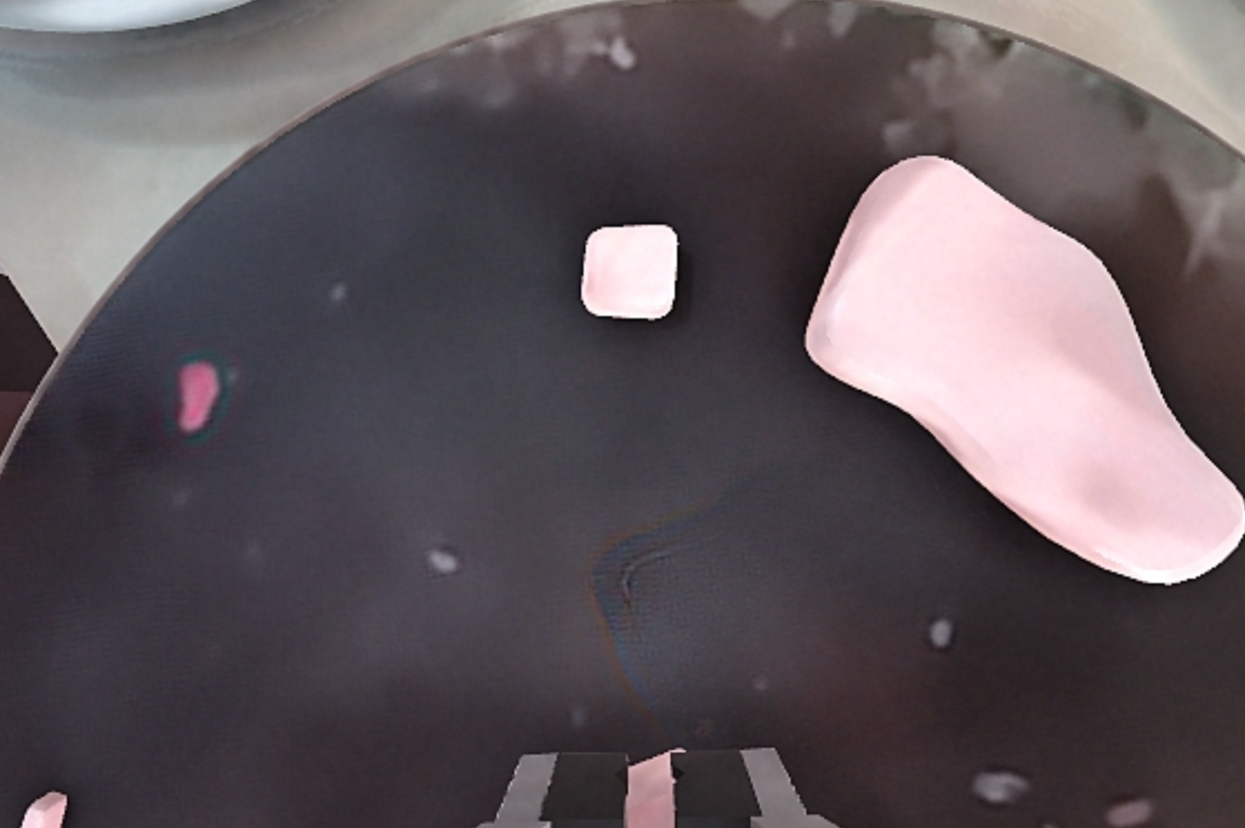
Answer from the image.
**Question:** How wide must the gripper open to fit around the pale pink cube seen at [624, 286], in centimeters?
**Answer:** 1.6 centimeters.

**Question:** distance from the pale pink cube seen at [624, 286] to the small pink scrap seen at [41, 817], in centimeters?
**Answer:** 14.0 centimeters.

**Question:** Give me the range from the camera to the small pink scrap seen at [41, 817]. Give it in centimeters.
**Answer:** 9.8 centimeters.

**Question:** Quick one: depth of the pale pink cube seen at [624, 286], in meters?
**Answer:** 0.098 meters.

